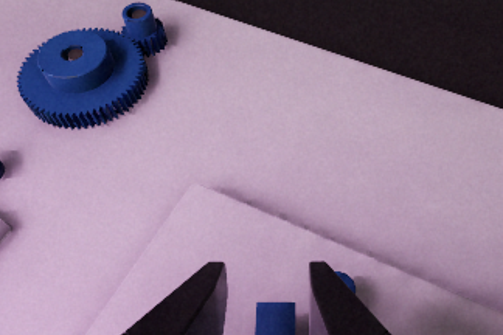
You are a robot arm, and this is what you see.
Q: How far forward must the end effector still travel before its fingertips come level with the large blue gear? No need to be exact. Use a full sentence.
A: The fingertips would come level with the large blue gear after a forward move of 0.13 metres.
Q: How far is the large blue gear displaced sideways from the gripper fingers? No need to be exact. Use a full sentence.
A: The lateral shift required before the jaws line up with the large blue gear is 0.10 metres to the left.
